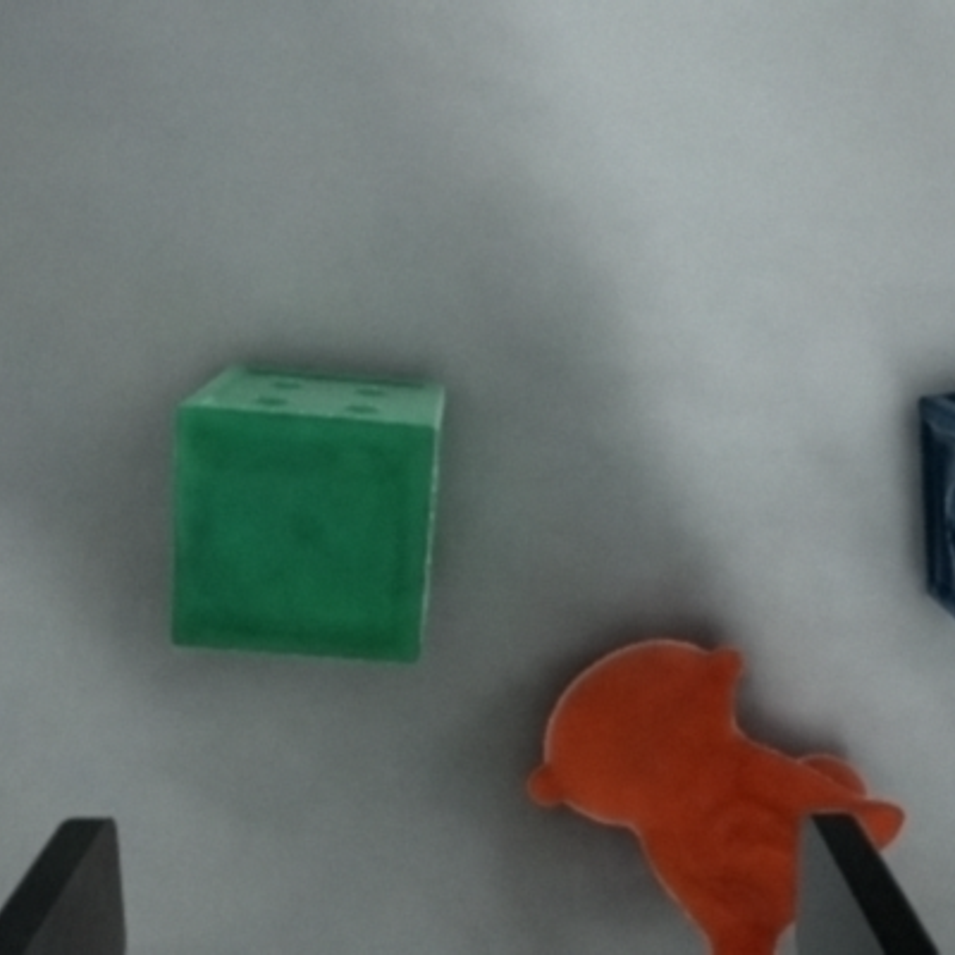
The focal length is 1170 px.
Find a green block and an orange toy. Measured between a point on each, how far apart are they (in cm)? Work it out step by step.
Green block: pixel (299, 464), depth ≈ 24.5 cm
Orange toy: pixel (688, 817), depth ≈ 28.7 cm
Offset in the image plane ≈ 12.4 cm
Depth offset = 28.7 − 24.5 = 4.2 cm
Total distance = √(offset in the image plane² + depth offset²) = √(12.4² + 4.2²) = 13.1 cm
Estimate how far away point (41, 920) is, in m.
0.12
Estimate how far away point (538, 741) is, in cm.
32.1
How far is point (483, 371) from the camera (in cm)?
29.5
